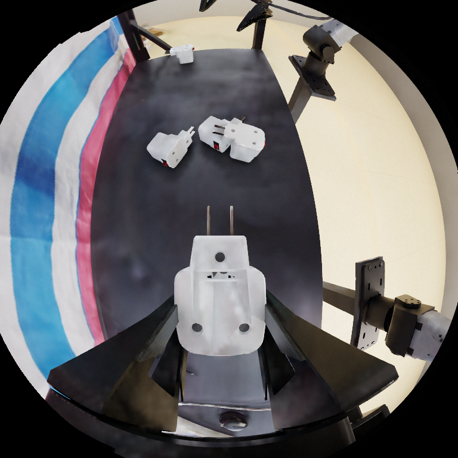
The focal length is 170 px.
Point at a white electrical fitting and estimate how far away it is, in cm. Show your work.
Location: (214, 294)
Edges: (174, 281), (265, 281)
Span in the image = 265 - 174 = 91 px
Actual span ≈ 4.0 cm
Distance from the camera = focal length · actual span / span in the image = 170 · 4.0 / 91 = 7.5 cm
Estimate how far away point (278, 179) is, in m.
0.27
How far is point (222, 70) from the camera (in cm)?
30.5
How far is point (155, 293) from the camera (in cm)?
24.6
